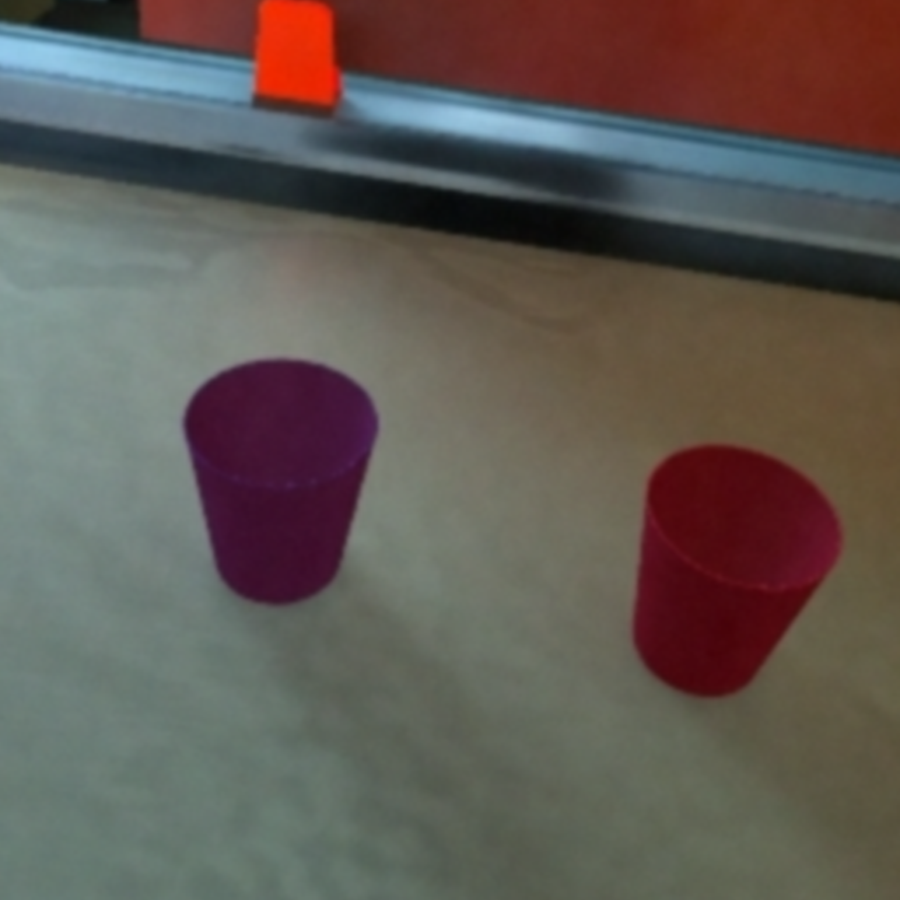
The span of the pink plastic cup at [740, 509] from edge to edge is 7.3 centimeters.
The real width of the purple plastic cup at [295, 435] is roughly 7.1 centimeters.
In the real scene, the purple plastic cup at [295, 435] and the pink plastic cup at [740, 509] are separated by 20.2 centimeters, point to point.
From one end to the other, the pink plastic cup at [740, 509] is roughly 10.5 centimeters.
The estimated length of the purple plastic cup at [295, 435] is 10.3 centimeters.
